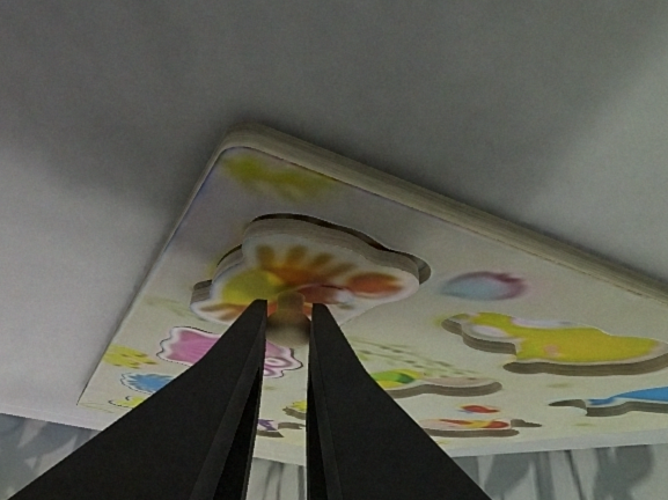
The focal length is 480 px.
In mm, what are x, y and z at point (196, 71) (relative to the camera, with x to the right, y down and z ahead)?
(-21, -28, 70)

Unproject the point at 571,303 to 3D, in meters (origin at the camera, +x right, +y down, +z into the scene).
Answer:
(0.055, 0.012, 0.118)

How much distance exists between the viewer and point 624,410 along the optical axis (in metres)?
0.21

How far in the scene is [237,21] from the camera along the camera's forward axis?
6.1cm

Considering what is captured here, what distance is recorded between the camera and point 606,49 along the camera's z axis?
0.06 metres

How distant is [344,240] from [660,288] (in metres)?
0.07

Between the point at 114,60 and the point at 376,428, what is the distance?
65 millimetres

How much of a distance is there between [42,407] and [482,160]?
45.0 cm

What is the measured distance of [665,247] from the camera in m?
0.10

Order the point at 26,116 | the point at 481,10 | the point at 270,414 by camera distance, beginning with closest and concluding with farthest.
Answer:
the point at 481,10 → the point at 26,116 → the point at 270,414

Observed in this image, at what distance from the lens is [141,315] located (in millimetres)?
151

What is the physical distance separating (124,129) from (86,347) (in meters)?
0.17

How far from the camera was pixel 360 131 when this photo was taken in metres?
0.08

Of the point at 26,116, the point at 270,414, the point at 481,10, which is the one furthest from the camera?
the point at 270,414

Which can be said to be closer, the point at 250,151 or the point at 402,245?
the point at 250,151

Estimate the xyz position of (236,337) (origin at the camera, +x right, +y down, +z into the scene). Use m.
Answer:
(-0.018, 0.015, 0.088)

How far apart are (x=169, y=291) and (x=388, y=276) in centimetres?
6.3

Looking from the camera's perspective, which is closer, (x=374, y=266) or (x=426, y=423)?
(x=374, y=266)

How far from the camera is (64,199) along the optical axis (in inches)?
4.18

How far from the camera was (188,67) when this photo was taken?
69 millimetres

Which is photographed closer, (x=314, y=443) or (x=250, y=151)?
(x=250, y=151)

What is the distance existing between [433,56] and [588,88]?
0.02 metres

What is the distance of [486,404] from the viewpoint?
0.703 feet
